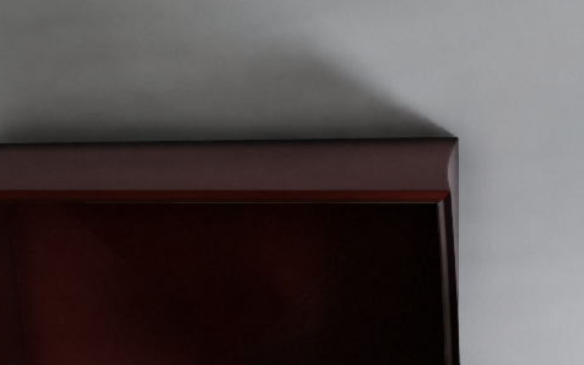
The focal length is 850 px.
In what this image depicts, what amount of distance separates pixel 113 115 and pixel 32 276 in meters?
0.049

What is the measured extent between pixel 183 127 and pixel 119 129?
0.017m

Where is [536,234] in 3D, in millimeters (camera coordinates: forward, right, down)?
(220, 65, 14)

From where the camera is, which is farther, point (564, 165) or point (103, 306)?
point (103, 306)

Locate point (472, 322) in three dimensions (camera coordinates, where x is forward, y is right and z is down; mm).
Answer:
(227, 49, 38)

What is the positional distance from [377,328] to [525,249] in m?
0.045

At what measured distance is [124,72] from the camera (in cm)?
22.5

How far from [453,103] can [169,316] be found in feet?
0.311

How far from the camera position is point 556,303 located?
8.76 inches

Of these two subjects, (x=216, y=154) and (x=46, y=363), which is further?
(x=46, y=363)

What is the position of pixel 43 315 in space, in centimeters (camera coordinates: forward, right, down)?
(23.9, -6.6, 3.6)

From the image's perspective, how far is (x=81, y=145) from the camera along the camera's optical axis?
0.225 meters

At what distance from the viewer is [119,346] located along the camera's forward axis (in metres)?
0.239

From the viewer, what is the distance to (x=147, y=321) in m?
0.236

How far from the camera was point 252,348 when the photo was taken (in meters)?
0.234

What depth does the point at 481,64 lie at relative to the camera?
0.699ft

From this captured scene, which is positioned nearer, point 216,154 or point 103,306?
point 216,154

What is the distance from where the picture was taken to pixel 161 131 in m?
0.227

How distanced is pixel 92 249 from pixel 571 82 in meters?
0.132

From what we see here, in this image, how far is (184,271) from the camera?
232mm

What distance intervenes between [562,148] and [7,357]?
0.501 ft
